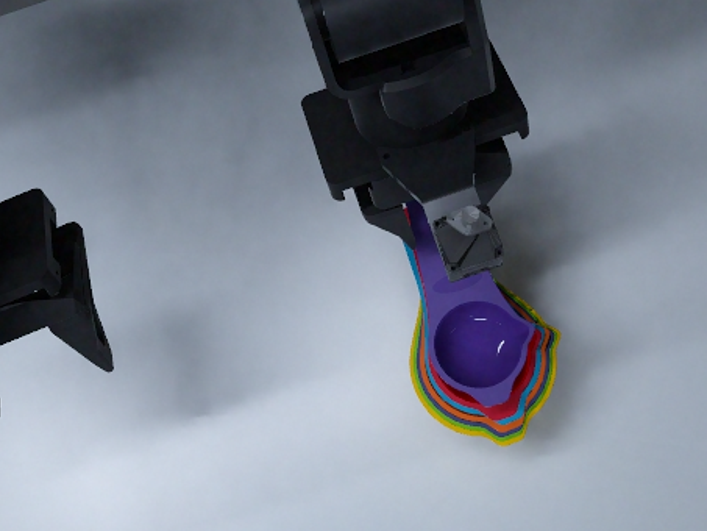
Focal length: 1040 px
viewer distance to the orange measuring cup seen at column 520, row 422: 580 millimeters
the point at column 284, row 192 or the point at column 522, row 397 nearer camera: the point at column 522, row 397
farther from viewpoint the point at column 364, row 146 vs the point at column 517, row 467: the point at column 517, row 467
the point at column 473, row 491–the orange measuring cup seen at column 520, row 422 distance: 76 millimeters
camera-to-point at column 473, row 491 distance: 634 millimeters
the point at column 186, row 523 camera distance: 653 millimeters
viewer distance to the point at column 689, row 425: 626 millimeters
